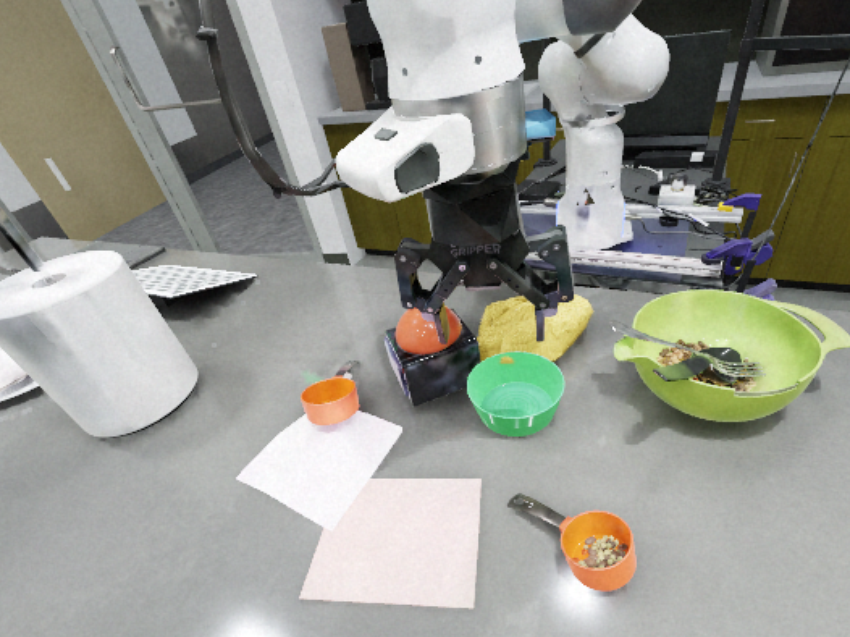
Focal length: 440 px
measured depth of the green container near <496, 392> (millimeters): 602
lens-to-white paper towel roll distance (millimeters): 536
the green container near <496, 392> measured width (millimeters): 117
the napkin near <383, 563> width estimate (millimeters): 167
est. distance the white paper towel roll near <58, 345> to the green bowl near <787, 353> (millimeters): 870
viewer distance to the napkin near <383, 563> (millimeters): 440
